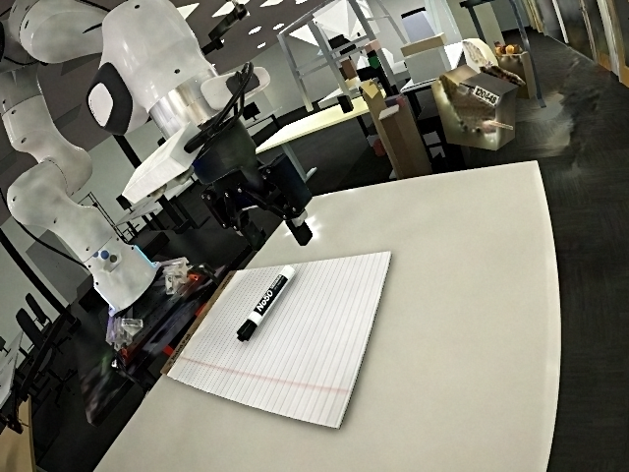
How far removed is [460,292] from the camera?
0.270 meters

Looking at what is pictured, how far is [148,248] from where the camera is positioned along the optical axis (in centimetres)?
101.1

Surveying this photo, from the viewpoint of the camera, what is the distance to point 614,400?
2.086 feet

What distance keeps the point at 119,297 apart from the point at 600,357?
5.464 ft

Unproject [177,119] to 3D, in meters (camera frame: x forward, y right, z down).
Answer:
(0.263, -0.133, -0.113)

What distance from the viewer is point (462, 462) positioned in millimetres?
151

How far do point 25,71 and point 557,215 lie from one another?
2377mm

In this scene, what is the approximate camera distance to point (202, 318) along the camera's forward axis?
17.49 inches

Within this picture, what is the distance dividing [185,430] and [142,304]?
513 mm

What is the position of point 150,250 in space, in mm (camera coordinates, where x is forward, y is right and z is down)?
(1016, -599, 52)

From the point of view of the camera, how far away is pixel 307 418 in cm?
23.4

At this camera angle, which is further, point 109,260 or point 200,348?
point 109,260

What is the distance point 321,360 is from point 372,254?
15.1 centimetres

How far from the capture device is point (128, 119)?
0.951ft

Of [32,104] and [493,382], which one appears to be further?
[32,104]

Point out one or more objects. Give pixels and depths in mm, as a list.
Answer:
- lined paper (319, 303): 351 mm
- marker (270, 300): 381 mm

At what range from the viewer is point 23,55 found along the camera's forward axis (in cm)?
31.4

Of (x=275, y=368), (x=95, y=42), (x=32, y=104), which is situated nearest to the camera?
(x=275, y=368)
